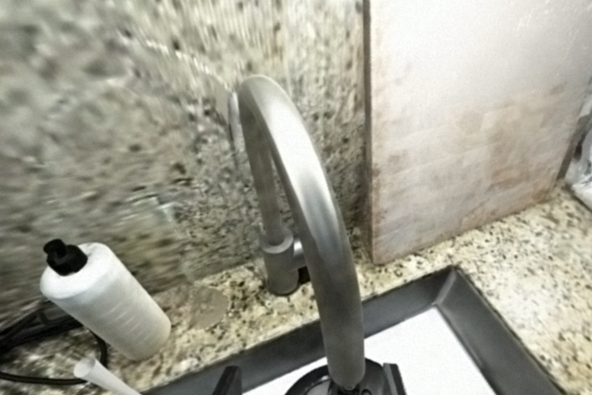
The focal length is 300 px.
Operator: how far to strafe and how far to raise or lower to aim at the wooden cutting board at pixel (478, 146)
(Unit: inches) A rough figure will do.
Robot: 9 to the right / 5 up
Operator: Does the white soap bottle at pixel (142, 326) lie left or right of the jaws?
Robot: left
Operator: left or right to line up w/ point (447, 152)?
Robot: right
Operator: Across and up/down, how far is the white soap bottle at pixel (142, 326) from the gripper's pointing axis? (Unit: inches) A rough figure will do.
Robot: 8 to the left / 3 down
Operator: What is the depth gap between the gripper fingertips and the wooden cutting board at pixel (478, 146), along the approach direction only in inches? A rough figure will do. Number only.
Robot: 11
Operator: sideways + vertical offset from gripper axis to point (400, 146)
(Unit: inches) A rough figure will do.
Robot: 4 to the right / 5 up
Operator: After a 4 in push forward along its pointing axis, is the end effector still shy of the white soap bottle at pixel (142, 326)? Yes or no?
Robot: Yes.
